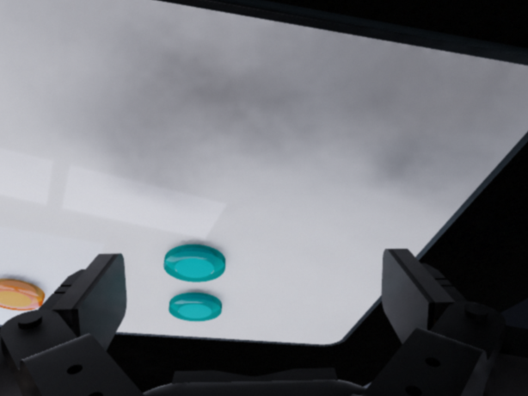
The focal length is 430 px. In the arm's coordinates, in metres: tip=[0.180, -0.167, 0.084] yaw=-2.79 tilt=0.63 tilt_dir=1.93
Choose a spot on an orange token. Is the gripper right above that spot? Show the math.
Orange token: at (4, 287)
Where the gripper would land: (253, 194)
Error right in the picture ≈ -0.121 m
Error up in the picture ≈ -0.061 m
Picture right, in the arm's axes = (cos(yaw), sin(yaw)) = (cos(-2.79), sin(-2.79)) = (-0.939, -0.344)
Picture up, in the arm's axes = (-sin(yaw), cos(yaw)) = (0.344, -0.939)
Move = error right × picture right + error up × picture up = -0.121 × (-0.939, -0.344) + (-0.061) × (0.344, -0.939) = (0.093, 0.099) m
New position = tip + move = (0.180, -0.167) + (0.093, 0.099) = (0.273, -0.068) m
Length of the move = √(0.093² + 0.099²) = 0.136 m
Lined up (within 0.02 m)? 0.136 ≥ 0.02, so no
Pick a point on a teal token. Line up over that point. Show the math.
Teal token: at (202, 302)
Where the gripper would land: (253, 194)
Error right in the picture ≈ -0.028 m
Error up in the picture ≈ -0.081 m
Picture right, in the arm's axes = (cos(yaw), sin(yaw)) = (cos(-2.79), sin(-2.79)) = (-0.939, -0.344)
Picture up, in the arm's axes = (-sin(yaw), cos(yaw)) = (0.344, -0.939)
Move = error right × picture right + error up × picture up = -0.028 × (-0.939, -0.344) + (-0.081) × (0.344, -0.939) = (-0.002, 0.086) m
New position = tip + move = (0.180, -0.167) + (-0.002, 0.086) = (0.178, -0.081) m
Length of the move = √((-0.002)² + 0.086²) = 0.086 m
Already lined up (within 0.02 m)? 0.086 ≥ 0.02, so no
